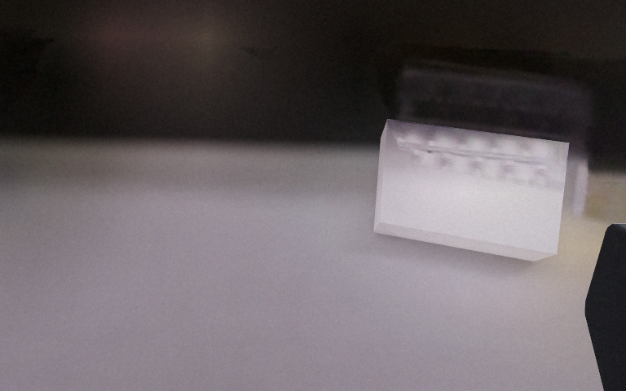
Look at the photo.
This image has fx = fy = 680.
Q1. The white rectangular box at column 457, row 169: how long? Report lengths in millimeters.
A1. 256 mm.

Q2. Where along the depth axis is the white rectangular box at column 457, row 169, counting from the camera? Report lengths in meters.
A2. 0.950 m.

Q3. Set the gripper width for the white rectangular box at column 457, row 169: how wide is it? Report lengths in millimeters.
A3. 172 mm.

